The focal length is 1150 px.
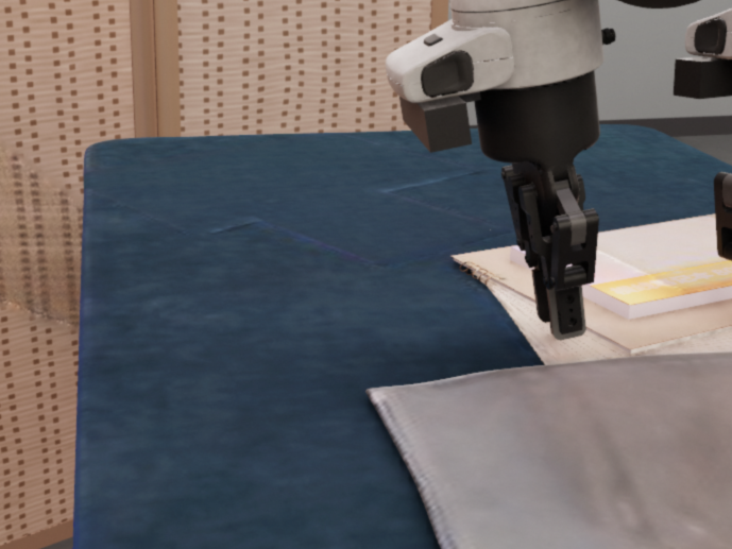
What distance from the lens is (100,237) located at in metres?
0.991

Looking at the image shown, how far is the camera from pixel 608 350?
77.0 cm

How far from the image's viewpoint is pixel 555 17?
0.659m

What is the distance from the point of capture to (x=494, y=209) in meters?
1.095

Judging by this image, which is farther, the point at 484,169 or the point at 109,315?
the point at 484,169

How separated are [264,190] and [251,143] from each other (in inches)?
8.02

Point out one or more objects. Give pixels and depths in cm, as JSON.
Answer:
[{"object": "beige notebook", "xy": [725, 313], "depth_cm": 82.8}]

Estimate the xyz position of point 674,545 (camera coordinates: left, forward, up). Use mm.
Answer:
(-142, 533, -125)

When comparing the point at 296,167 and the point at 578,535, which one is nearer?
the point at 578,535

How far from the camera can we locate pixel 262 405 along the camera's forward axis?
2.265ft

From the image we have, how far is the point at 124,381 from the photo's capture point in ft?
2.354

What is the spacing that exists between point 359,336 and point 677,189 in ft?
1.692

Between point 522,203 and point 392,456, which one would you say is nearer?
point 392,456

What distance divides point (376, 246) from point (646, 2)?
437mm

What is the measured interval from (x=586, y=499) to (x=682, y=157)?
820 mm

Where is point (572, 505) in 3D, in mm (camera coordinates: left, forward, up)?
(-100, 561, -113)

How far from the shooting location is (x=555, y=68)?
66.9cm

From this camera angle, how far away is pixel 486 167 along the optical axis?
124.9 centimetres
